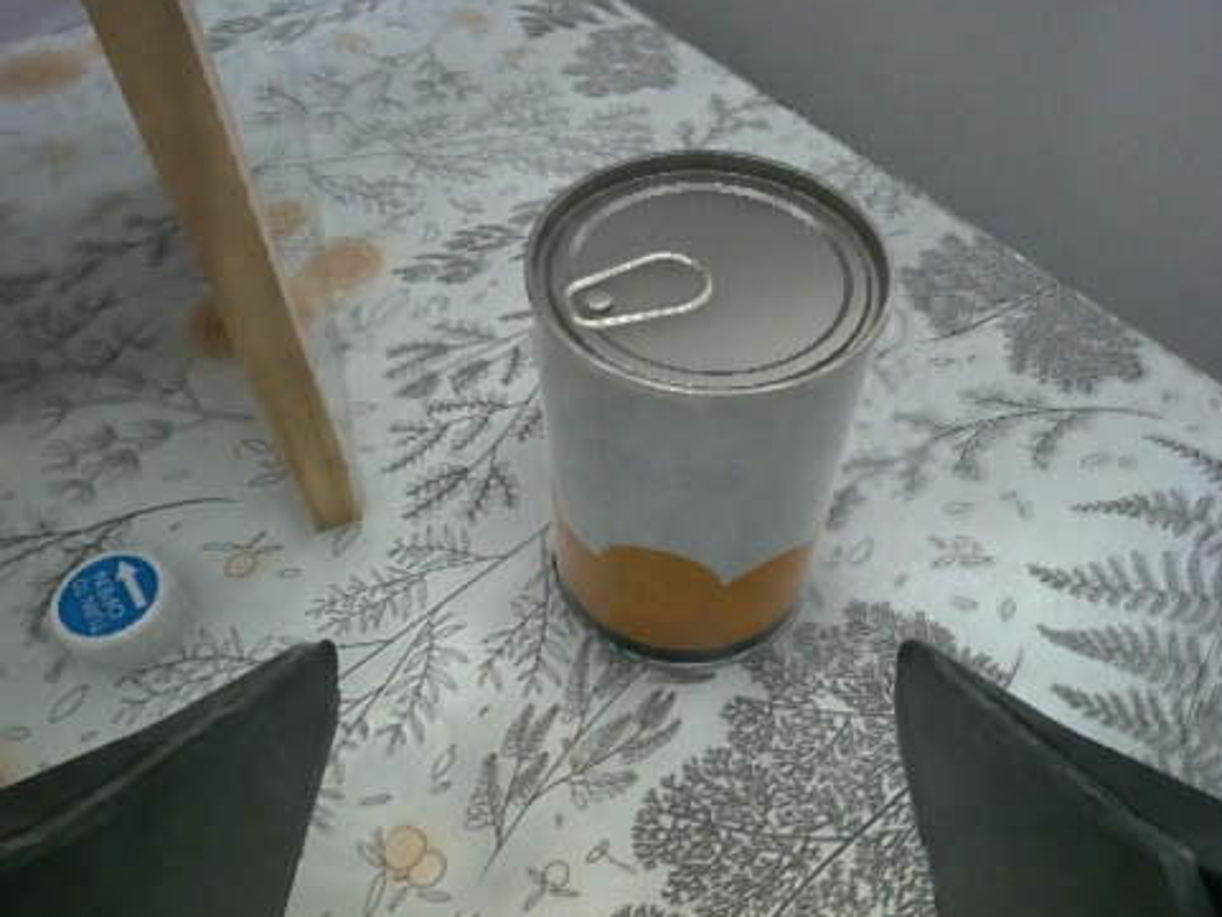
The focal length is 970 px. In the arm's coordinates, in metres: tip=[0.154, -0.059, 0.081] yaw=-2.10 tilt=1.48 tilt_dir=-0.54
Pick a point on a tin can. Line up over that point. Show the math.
Tin can: pixel (755, 339)
Where the gripper would land: (616, 843)
Gap right in the image ≈ 0.027 m
Gap up in the image ≈ 0.063 m
Image right, in the arm's axes = (cos(yaw), sin(yaw)) = (cos(-2.10), sin(-2.10)) = (-0.505, -0.863)
Image up, in the arm's axes = (-sin(yaw), cos(yaw)) = (0.863, -0.505)
Move = gap right × image right + gap up × image up = 0.027 × (-0.505, -0.863) + 0.063 × (0.863, -0.505) = (0.041, -0.055) m
New position = tip + move = (0.154, -0.059) + (0.041, -0.055) = (0.195, -0.114) m
Length of the move = √(0.041² + (-0.055)²) = 0.069 m
Lined up already (within 0.02 m)? 0.069 ≥ 0.02, so no
